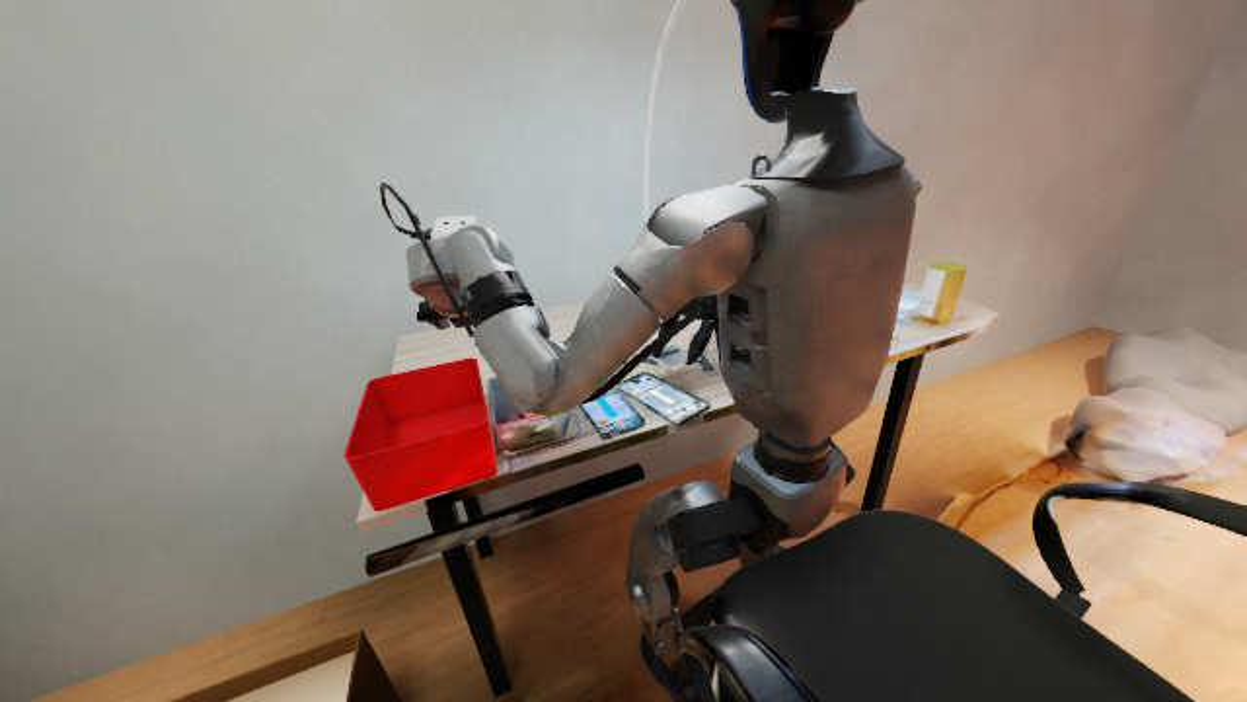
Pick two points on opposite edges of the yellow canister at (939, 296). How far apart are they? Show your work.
Physical size ≈ 12.7 cm
Edge pixels: (932, 323), (949, 263)
Size in pixels = sqrt((949 - 932)^2 + (323 - 263)^2) = 62 px
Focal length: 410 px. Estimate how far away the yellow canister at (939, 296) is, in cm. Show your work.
Depth = focal length * physical size / size in pixels = 410 * 12.7 / 62 = 84.0 cm
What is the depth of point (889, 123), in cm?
134.7
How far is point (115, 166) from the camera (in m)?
0.739
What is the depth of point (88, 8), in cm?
66.3
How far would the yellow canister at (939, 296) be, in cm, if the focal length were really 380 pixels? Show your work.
Depth = focal length * physical size / size in pixels = 380 * 12.7 / 62 = 77.8 cm
